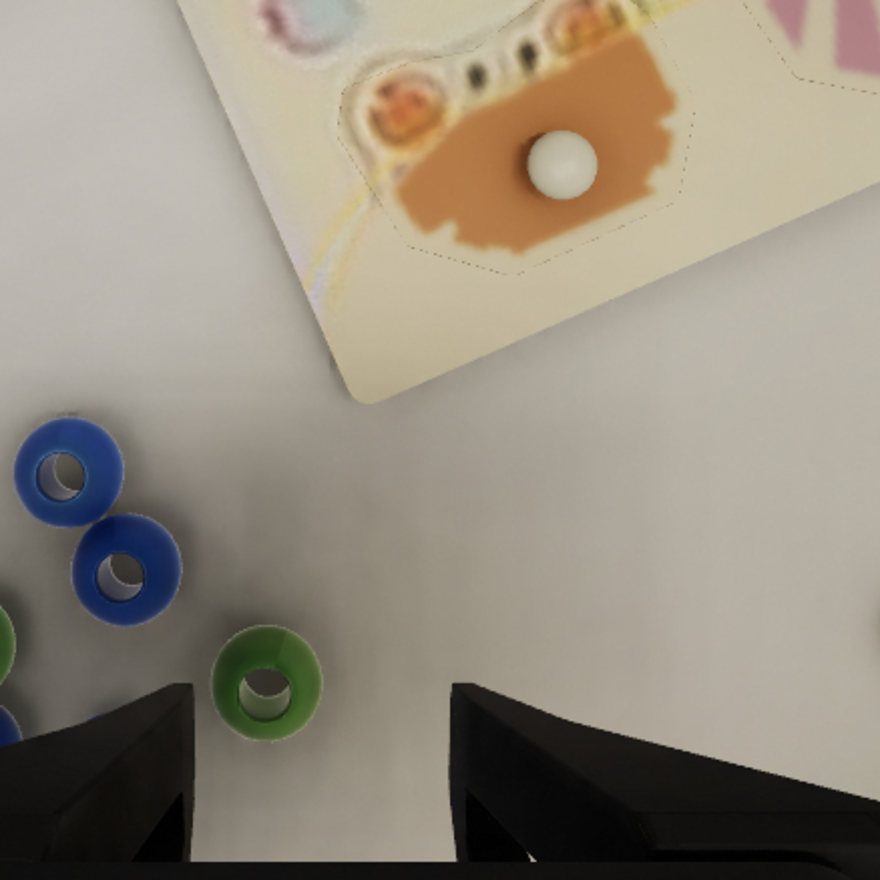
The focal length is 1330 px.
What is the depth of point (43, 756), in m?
0.107
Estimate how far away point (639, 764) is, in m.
0.103
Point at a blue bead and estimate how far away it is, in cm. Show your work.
Position in the image: (49, 511)
Endpoints: (29, 512), (108, 432)
Apparent size = √((108 − 29)² + (512 − 432)²) = 112 px
Real size ≈ 1.9 cm
Distance from the camera = focal length × real size / apparent size = 1330 × 1.9 / 112 = 22.6 cm
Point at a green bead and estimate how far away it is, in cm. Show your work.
Position in the image: (228, 666)
Endpoints: (267, 625), (267, 741)
Apparent size = 741 − 625 = 116 px
Real size ≈ 1.9 cm
Distance from the camera = focal length × real size / apparent size = 1330 × 1.9 / 116 = 21.8 cm
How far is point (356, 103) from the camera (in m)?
0.235
